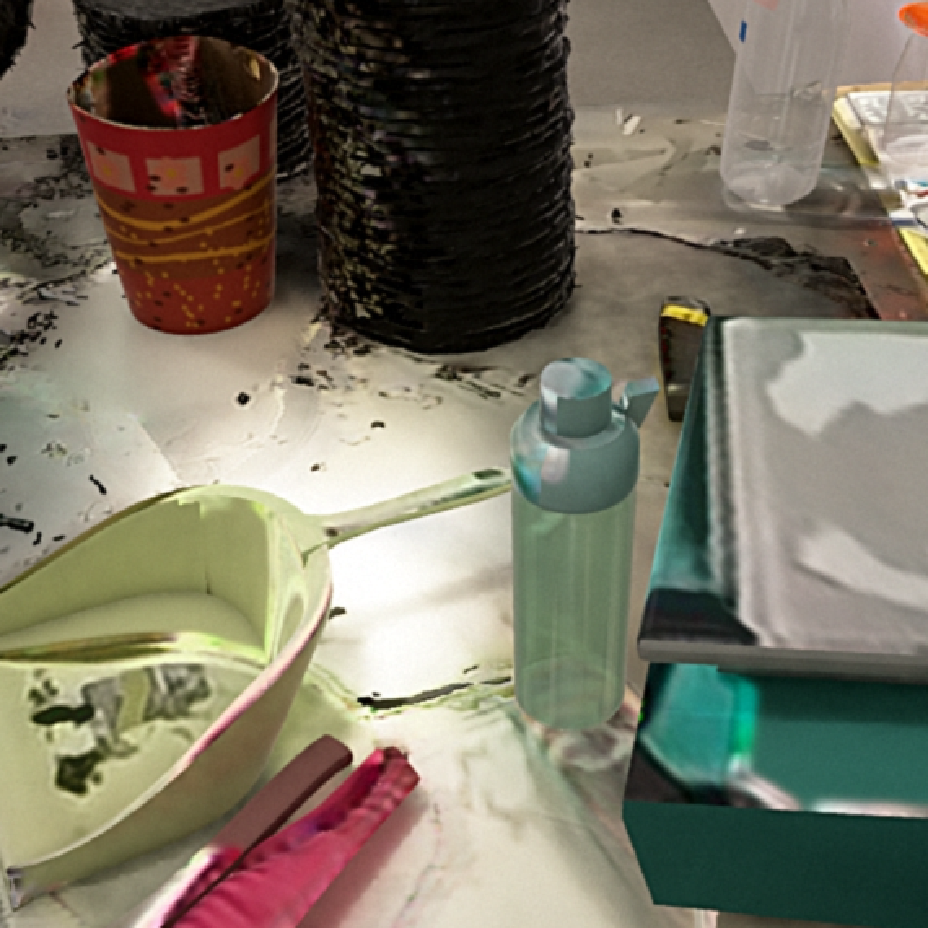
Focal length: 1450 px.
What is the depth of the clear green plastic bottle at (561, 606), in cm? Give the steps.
Actual size ≈ 6.6 cm
Endpoints: (513, 606), (630, 606)
Size in the image = 630 - 513 = 117 px
Depth = focal length × actual size / size in the image = 1450 × 6.6 / 117 = 81.8 cm
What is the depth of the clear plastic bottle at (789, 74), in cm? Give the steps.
Actual size ≈ 9.2 cm
Endpoints: (734, 64), (838, 84)
Size in the image = √((838 - 734)² + (84 - 64)²) = 106 px
Depth = focal length × actual size / size in the image = 1450 × 9.2 / 106 = 125.8 cm
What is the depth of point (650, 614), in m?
0.623
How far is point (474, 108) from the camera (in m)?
1.047
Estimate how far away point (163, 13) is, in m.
1.236
